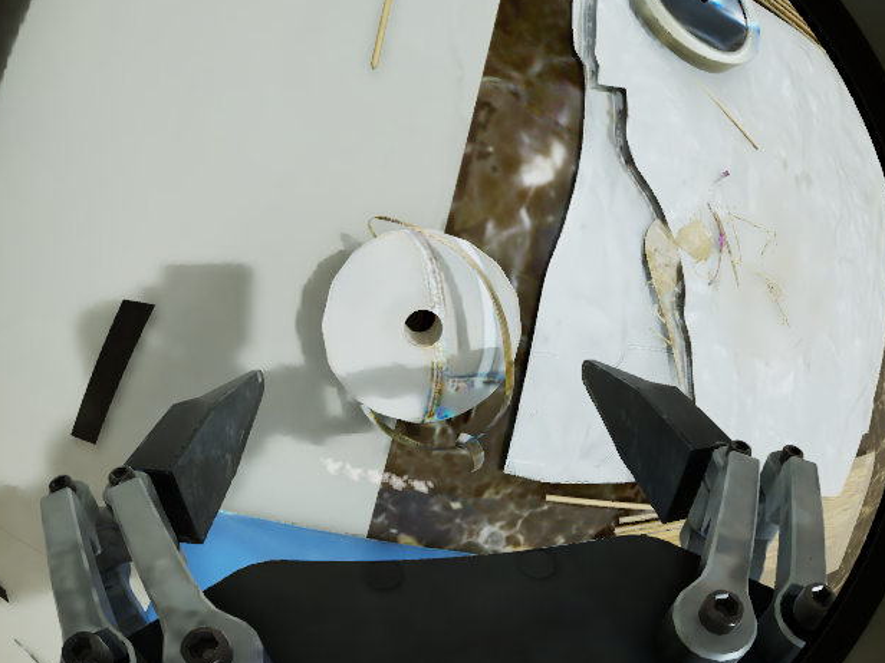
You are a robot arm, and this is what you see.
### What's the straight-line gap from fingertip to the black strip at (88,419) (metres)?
0.220m

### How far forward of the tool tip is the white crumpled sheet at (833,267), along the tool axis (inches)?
2.9in

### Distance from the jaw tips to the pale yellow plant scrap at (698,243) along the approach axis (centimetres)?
7.0cm

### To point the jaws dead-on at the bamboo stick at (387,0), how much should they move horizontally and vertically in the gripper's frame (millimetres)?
Left 14mm; up 155mm

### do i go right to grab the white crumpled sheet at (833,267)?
Yes

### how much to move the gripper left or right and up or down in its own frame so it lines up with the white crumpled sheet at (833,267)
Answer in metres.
Right 0.296m; up 0.037m

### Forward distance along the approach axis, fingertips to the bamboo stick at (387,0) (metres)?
0.103m

